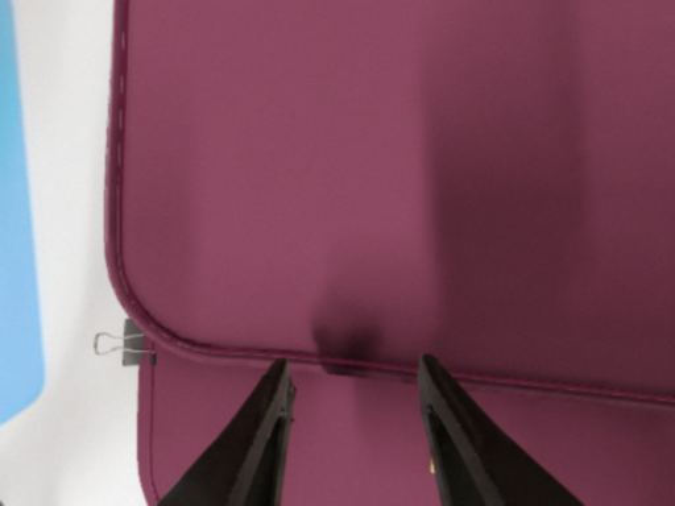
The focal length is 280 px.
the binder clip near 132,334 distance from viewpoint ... 14.9 centimetres.
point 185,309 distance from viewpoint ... 11.8 centimetres.
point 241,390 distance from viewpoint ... 15.3 centimetres.
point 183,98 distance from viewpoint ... 10.4 centimetres.
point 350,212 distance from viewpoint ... 10.5 centimetres.
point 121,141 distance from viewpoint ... 10.6 centimetres.
